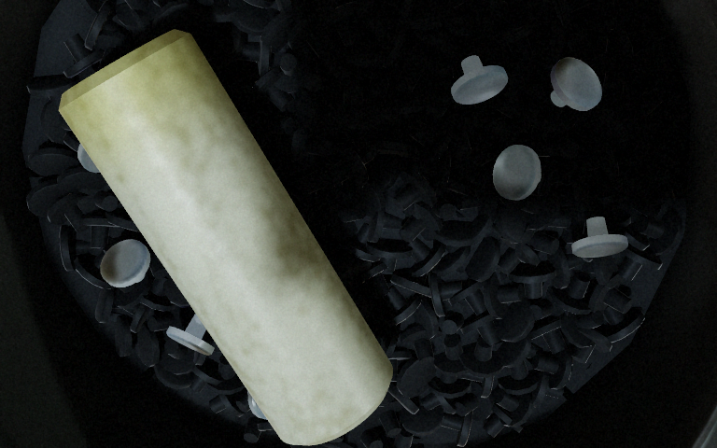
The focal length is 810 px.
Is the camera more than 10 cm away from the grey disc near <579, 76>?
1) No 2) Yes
2
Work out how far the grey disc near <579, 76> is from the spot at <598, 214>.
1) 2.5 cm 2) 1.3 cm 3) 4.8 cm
3
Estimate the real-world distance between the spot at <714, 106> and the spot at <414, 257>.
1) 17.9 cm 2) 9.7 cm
2
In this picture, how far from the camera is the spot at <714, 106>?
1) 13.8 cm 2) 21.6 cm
2
